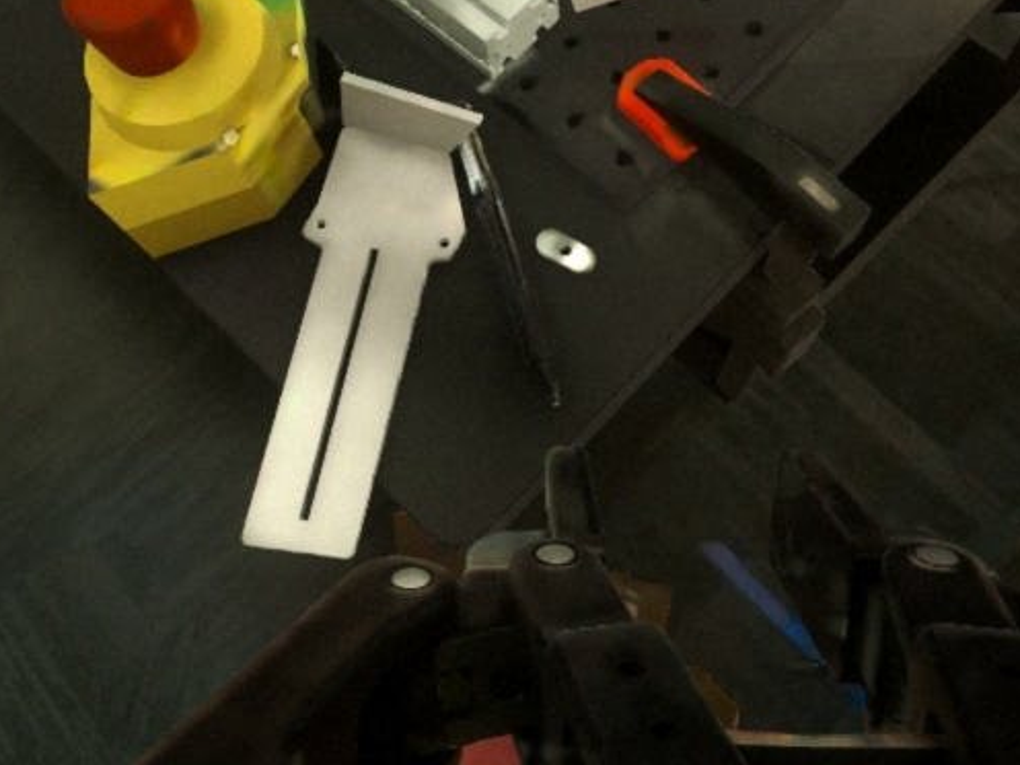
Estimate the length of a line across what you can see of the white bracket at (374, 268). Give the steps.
True span ≈ 17.1 cm
Endpoints: (304, 552), (418, 94)
Span in pixels = sqrt((418 - 304)^2 + (552 - 94)^2) = 472 px
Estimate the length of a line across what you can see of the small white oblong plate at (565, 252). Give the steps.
True span ≈ 2.4 cm
Endpoints: (538, 236), (592, 267)
Span in pixels = sqrt((592 - 538)^2 + (267 - 236)^2) = 62 px
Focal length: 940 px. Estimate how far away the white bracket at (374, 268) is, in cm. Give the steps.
Distance from the camera = focal length * true span / span in pixels = 940 * 17.1 / 472 = 34.1 cm
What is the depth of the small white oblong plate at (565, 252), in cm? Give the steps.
Distance from the camera = focal length * true span / span in pixels = 940 * 2.4 / 62 = 36.4 cm
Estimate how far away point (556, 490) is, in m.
0.144
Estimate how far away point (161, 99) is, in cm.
32.0
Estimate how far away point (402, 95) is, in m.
0.346
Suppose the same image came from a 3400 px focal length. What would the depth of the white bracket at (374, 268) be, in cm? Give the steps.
Distance from the camera = focal length * true span / span in pixels = 3400 * 17.1 / 472 = 123.2 cm
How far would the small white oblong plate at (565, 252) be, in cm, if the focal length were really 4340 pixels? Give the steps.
Distance from the camera = focal length * true span / span in pixels = 4340 * 2.4 / 62 = 168.0 cm
